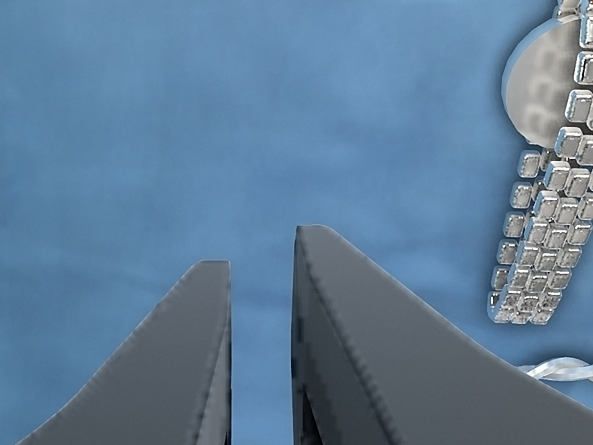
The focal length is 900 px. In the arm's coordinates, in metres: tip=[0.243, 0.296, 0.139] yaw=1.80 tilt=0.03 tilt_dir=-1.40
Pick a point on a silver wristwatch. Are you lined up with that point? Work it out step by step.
Silver wristwatch: pixel (576, 72)
Where the gripper would land: (267, 37)
Offset right in the picture: about 0.041 m
Offset up in the picture: about 0.001 m
Picture right, in the arm's axes = (cos(yaw), sin(yaw)) = (cos(1.80), sin(1.80)) = (-0.227, 0.974)
Picture up, in the arm's axes = (-sin(yaw), cos(yaw)) = (-0.974, -0.227)
Move = offset right * picture right + offset up * picture up = 0.041 * (-0.227, 0.974) + 0.001 * (-0.974, -0.227) = (-0.010, 0.040) m
Target = tip + move = (0.243, 0.296) + (-0.010, 0.040) = (0.233, 0.336) m
Distance to move = sqrt((-0.010)^2 + 0.040^2) = 0.041 m
Lined up (within 0.02 m)? 0.041 >= 0.02, so no
